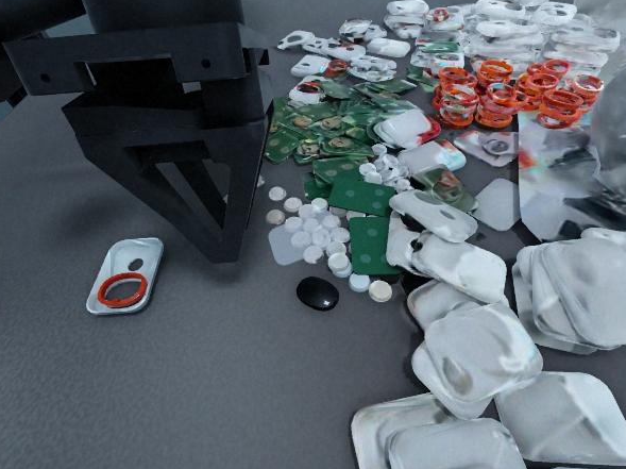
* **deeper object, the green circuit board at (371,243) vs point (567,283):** The green circuit board at (371,243)
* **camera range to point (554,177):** 218 mm
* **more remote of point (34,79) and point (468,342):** Point (468,342)
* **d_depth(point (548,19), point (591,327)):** 171 mm
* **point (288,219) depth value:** 215 mm
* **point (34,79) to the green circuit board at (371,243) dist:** 170 mm
